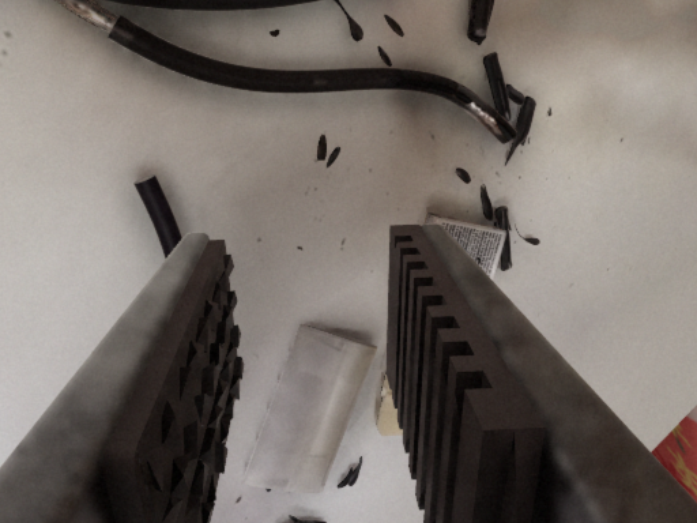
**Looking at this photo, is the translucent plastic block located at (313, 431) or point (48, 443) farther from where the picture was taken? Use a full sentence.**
Of the pair the translucent plastic block located at (313, 431) and point (48, 443), the one farther out is the translucent plastic block located at (313, 431).

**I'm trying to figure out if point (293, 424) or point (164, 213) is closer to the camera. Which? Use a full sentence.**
In this photo, of point (293, 424) and point (164, 213), the one closer to the camera is point (164, 213).

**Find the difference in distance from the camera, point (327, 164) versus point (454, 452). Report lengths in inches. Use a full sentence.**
Compared with point (454, 452), point (327, 164) is farther from the lens by 3.4 in.

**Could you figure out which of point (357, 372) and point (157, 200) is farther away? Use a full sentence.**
From the camera's viewpoint, the farther of point (357, 372) and point (157, 200) is point (357, 372).

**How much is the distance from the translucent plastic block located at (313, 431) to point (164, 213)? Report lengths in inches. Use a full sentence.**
The estimated distance from point (164, 213) to the translucent plastic block located at (313, 431) is 2.9 in.

